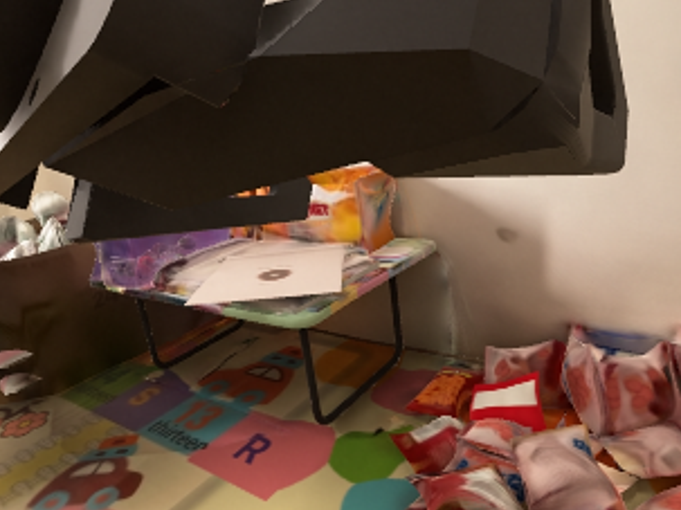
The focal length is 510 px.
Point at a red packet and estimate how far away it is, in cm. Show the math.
Location: (520, 398)
Opposite edges: (469, 410), (538, 401)
Size in pixels = sqrt((538 - 469)^2 + (410 - 401)^2) = 70 px
Physical size ≈ 7.8 cm
Distance from the camera = focal length * physical size / size in pixels = 510 * 7.8 / 70 = 56.8 cm
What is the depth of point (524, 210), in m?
0.641
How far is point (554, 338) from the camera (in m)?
0.668
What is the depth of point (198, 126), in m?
0.061
